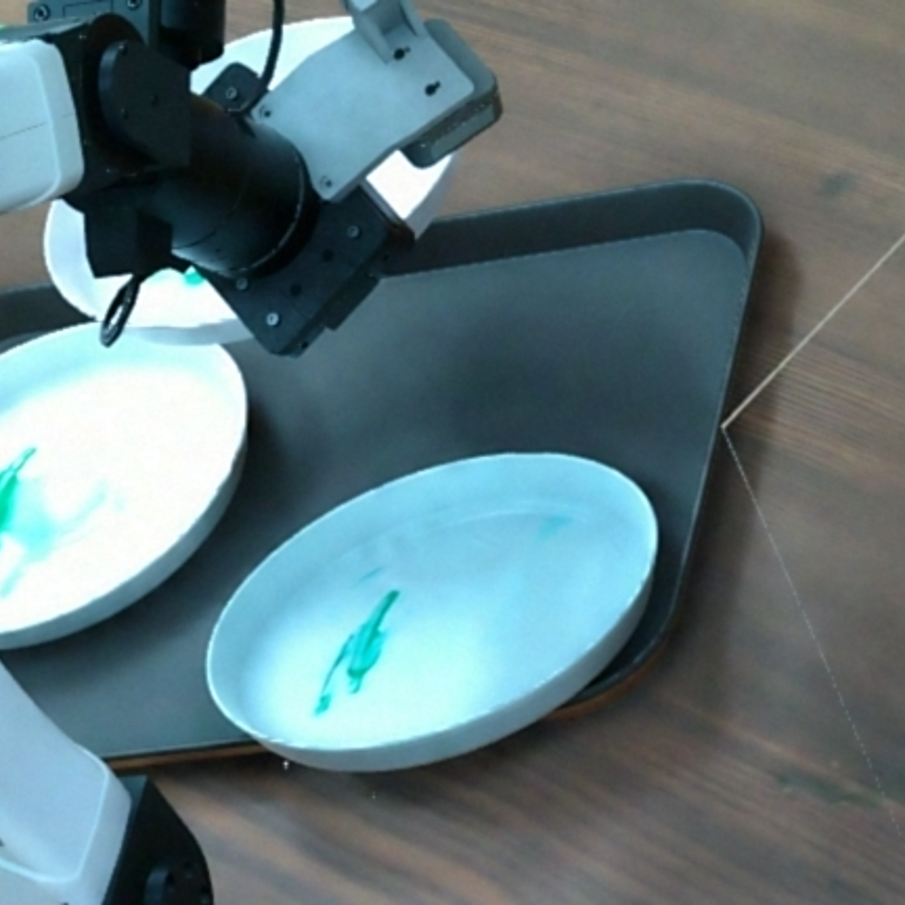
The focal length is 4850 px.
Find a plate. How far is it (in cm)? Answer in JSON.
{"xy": [346, 616], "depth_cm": 191.9}
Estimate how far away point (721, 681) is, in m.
1.831
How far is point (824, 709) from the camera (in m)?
1.799
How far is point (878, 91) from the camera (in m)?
2.049
